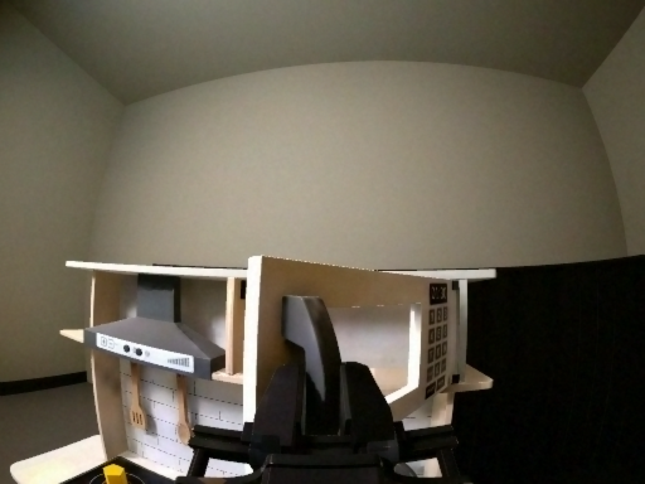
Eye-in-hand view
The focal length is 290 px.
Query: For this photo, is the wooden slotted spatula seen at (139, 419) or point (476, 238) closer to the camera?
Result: The wooden slotted spatula seen at (139, 419).
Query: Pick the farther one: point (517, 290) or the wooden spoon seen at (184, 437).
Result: Point (517, 290).
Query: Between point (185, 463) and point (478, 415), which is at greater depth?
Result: Point (478, 415).
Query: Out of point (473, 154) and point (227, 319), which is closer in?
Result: Point (227, 319).
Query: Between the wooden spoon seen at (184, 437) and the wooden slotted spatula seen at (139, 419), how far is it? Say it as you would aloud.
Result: Eleven centimetres.
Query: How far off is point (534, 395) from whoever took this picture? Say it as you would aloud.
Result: Ninety centimetres.
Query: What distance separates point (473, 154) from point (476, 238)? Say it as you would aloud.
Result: Fifty-eight centimetres.
